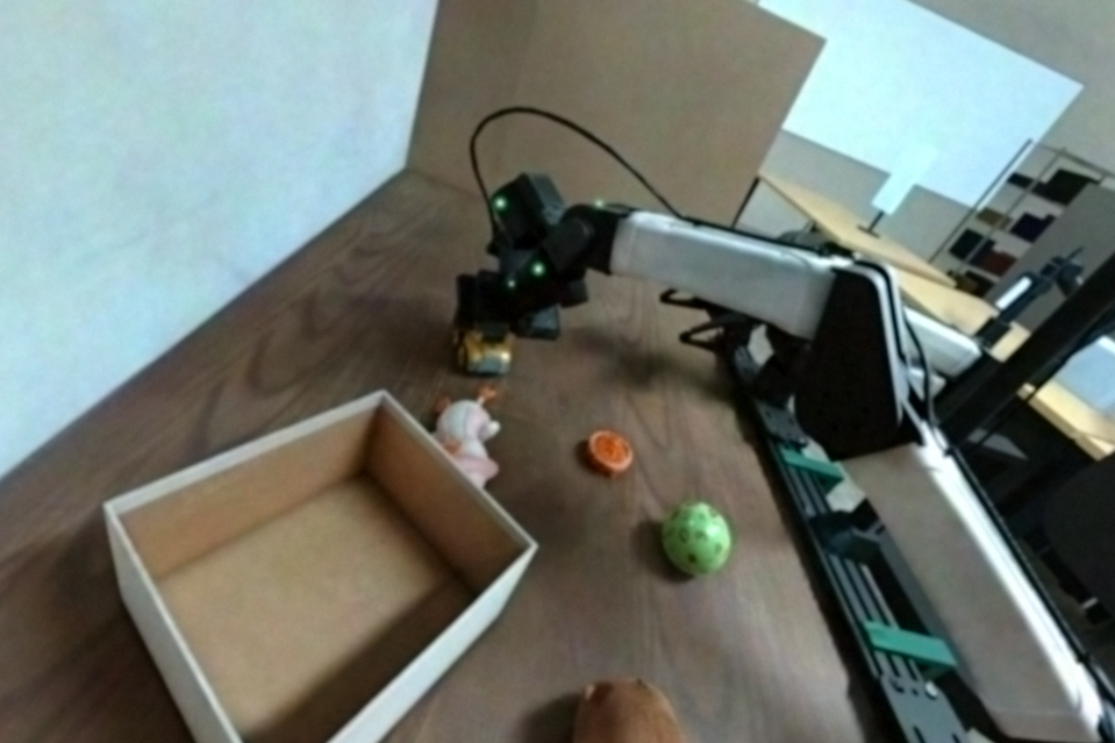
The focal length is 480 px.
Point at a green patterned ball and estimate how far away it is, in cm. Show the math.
Position in the image: (697, 543)
Endpoints: (663, 538), (728, 538)
Size in pixels = 728 − 663 = 65 px
Actual size ≈ 6.3 cm
Distance from the camera = focal length × actual size / size in pixels = 480 × 6.3 / 65 = 46.5 cm
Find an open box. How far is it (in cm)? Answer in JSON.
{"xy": [278, 622], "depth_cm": 33.9}
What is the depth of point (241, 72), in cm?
47.0
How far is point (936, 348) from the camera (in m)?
0.701
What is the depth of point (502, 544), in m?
0.365
